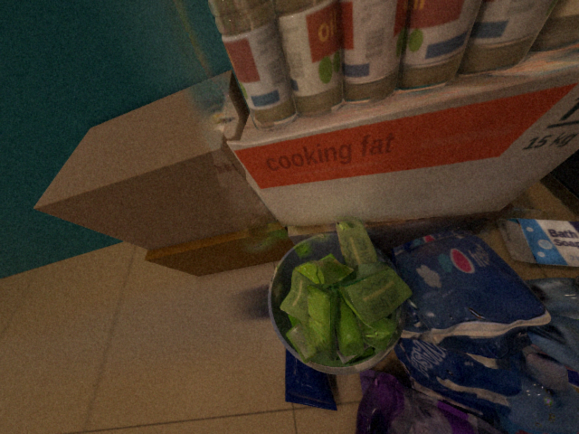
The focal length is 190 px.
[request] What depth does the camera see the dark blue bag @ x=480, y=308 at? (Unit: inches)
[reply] 8.5 inches.
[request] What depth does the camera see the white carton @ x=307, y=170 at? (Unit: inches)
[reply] 8.8 inches.
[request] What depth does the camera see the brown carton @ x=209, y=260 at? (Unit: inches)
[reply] 19.5 inches.
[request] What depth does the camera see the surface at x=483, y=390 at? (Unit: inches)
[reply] 10.3 inches.
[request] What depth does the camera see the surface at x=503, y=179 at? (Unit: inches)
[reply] 9.0 inches.
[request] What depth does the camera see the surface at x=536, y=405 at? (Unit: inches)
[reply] 9.2 inches.
